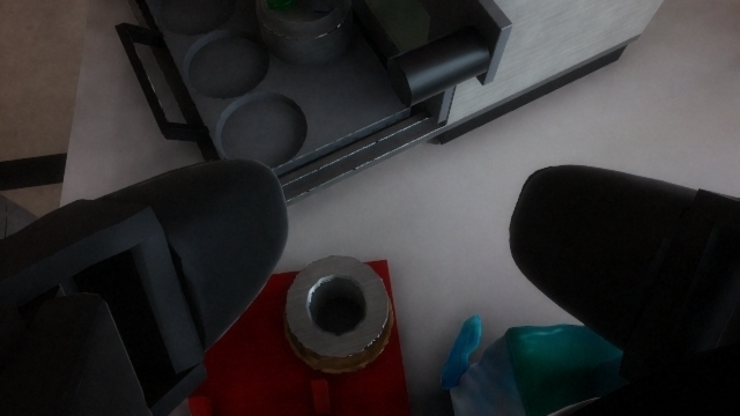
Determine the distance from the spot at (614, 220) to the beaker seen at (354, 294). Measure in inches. 6.7 in.
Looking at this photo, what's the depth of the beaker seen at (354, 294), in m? 0.233 m.
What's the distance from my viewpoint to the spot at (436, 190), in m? 0.280 m.
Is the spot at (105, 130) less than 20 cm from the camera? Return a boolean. False
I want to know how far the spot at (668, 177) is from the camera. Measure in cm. 28.4 cm.
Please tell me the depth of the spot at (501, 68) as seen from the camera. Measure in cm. 24.4 cm.
